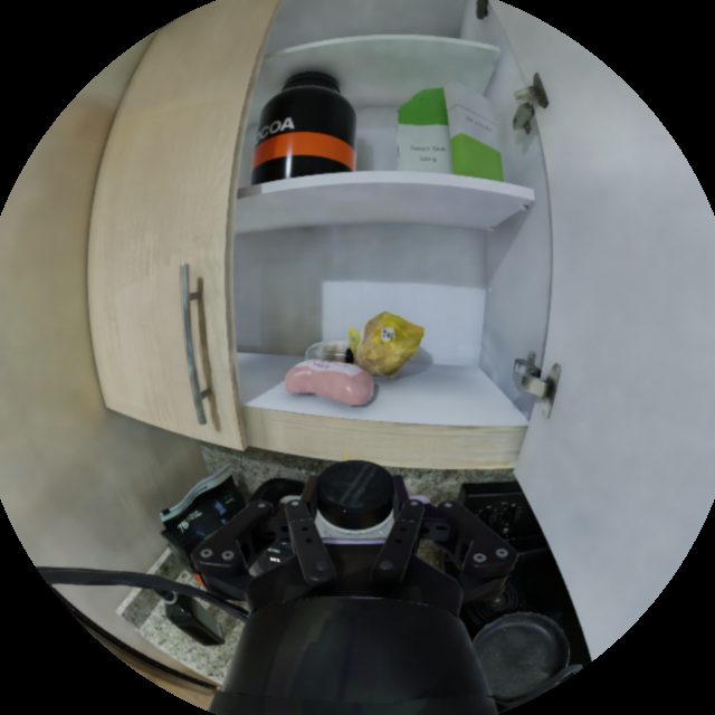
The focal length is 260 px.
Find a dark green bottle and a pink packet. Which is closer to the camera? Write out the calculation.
Dark green bottle: at (187, 602), depth ≈ 29.8 cm
Pink packet: at (356, 388), depth ≈ 33.7 cm
Compare the depths: 29.8 < 33.7
Answer: dark green bottle
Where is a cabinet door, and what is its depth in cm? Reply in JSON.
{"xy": [163, 318], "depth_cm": 30.9}
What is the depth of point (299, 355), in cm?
60.3
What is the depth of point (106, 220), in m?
0.287
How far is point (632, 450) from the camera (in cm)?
10.2
